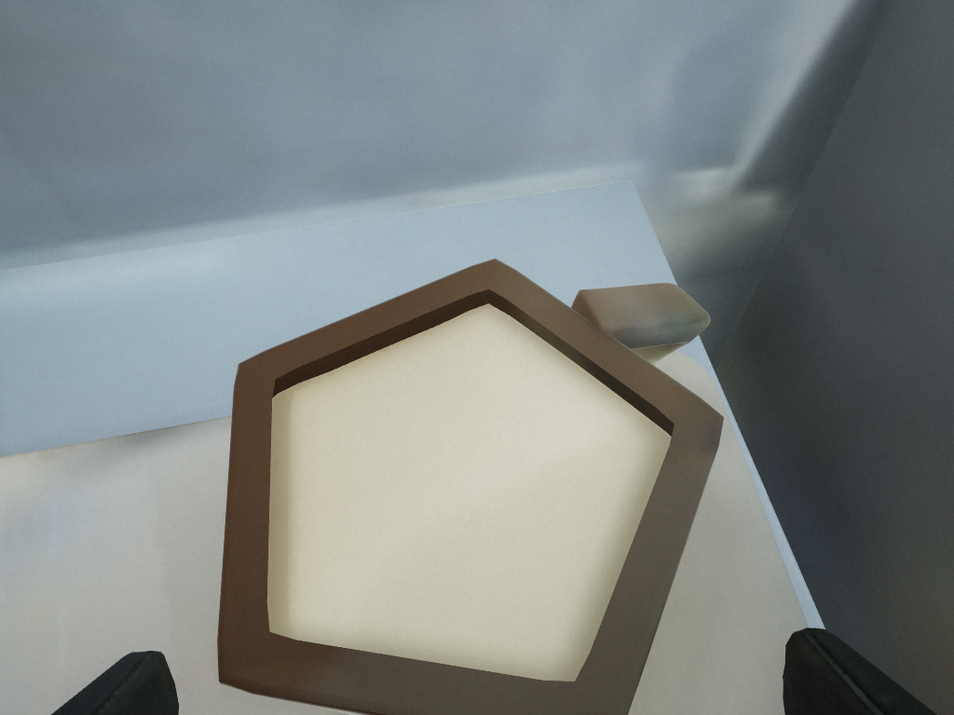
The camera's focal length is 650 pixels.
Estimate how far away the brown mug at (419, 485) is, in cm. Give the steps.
Actual span ≈ 8.3 cm
Endpoints: (228, 473), (699, 504)
Span in the image = sqrt((699 - 228)^2 + (504 - 473)^2) = 472 px
Distance from the camera = focal length * actual span / span in the image = 650 * 8.3 / 472 = 11.4 cm
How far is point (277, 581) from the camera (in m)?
0.112
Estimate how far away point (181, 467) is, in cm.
19.6
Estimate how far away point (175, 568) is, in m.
0.179
